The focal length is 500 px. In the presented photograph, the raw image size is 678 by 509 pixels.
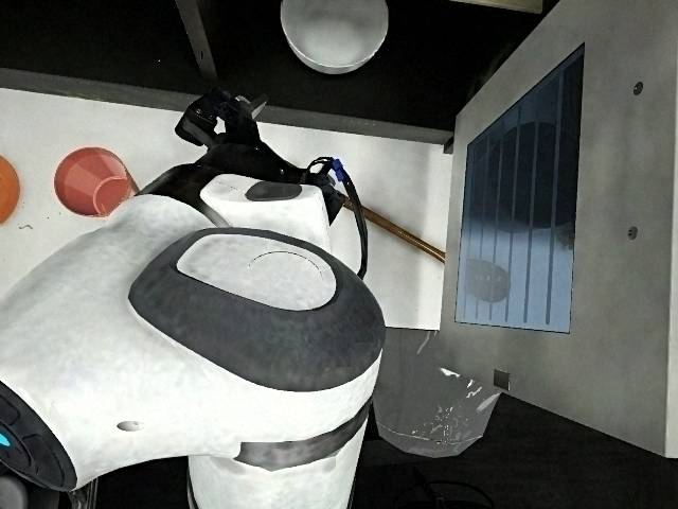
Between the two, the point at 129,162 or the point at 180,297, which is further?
the point at 129,162

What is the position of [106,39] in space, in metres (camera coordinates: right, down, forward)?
(-0.257, -0.237, 0.555)

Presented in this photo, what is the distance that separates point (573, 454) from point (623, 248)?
1.514 meters

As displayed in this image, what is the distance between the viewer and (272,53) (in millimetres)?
573

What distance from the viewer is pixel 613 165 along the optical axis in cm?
28.0

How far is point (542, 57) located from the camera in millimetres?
382

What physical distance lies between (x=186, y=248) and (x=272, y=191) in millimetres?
85

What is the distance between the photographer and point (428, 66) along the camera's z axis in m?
0.591

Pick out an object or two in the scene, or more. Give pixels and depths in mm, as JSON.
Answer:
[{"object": "red cup", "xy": [77, 186], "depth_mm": 572}, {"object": "wooden spoon", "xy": [413, 241], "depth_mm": 635}]

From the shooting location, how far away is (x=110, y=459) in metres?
0.197

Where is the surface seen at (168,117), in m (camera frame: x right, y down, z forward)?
(-0.214, -0.173, 0.634)

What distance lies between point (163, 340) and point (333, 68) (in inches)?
15.94

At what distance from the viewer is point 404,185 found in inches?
25.82

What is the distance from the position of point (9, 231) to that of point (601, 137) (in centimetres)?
62.6

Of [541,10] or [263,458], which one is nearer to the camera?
[263,458]

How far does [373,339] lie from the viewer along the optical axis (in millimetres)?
216

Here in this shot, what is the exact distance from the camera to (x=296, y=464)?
0.219 m

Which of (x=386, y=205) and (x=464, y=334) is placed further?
(x=386, y=205)
